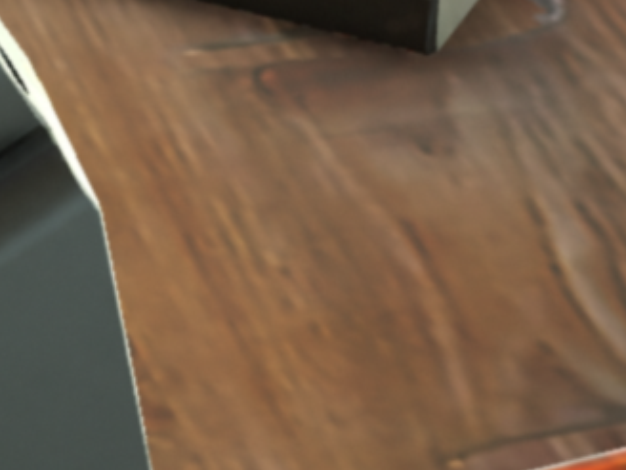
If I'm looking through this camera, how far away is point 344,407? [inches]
About 34.7 in.
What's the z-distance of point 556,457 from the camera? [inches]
The depth is 34.3 in.
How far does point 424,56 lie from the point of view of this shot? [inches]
It's about 38.7 in away.
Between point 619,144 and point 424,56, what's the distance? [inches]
That's roughly 1.8 in.
